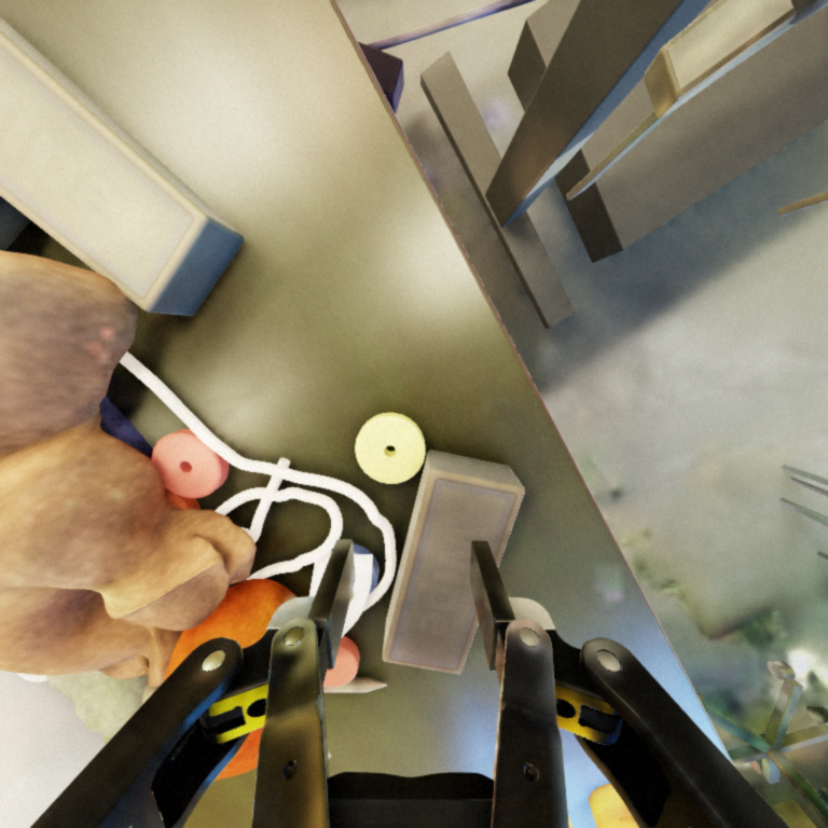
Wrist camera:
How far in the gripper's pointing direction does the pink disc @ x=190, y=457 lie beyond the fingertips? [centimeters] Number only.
3.9

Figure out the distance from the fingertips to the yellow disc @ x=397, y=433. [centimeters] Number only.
5.8

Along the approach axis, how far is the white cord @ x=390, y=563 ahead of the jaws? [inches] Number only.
1.5

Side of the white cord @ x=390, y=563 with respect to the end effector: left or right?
left

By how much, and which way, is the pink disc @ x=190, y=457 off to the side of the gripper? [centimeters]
12.1 left

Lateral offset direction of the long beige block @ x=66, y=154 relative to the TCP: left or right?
left

